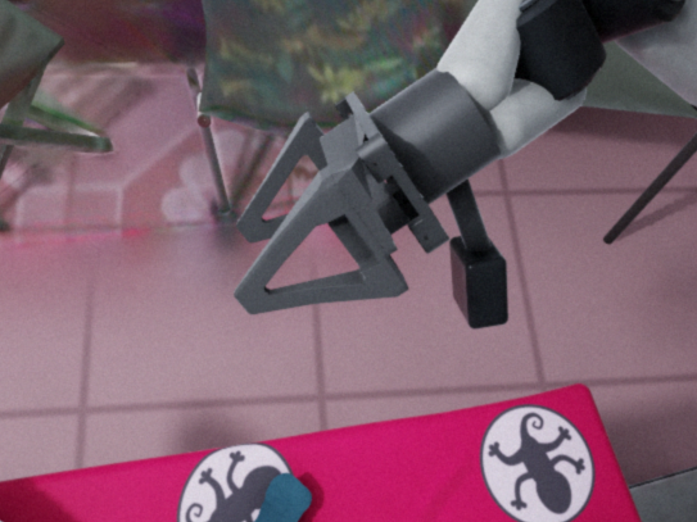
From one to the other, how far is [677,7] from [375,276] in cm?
22.7

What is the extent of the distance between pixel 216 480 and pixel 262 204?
0.381 metres

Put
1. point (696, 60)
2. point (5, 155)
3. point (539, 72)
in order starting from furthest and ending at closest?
point (5, 155) → point (696, 60) → point (539, 72)

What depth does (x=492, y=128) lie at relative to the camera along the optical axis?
37.9 cm

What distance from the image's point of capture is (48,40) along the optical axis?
48.45 inches

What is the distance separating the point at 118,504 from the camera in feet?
2.333

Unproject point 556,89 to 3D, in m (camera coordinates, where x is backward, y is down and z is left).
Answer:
(-0.396, -0.090, -0.108)

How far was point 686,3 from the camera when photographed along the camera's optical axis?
0.428m

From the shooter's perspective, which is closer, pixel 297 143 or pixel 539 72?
pixel 539 72

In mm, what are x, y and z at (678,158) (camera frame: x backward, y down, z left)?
(-1237, -167, -538)

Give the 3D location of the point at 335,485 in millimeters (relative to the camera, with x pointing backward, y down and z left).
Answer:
(-739, 218, 12)

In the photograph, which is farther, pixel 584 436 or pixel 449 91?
pixel 584 436

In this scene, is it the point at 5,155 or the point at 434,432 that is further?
the point at 5,155

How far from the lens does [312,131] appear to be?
0.437m

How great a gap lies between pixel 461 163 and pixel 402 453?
0.451 m

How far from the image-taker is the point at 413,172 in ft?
1.226

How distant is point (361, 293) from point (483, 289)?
0.086 metres

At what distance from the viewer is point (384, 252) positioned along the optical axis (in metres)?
0.345

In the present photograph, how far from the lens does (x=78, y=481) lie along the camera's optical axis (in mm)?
716

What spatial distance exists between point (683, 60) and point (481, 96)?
0.165 m

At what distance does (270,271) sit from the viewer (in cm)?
35.9

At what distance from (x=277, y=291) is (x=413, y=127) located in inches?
4.07

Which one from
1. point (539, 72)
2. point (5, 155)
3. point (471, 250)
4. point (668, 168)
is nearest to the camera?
point (539, 72)
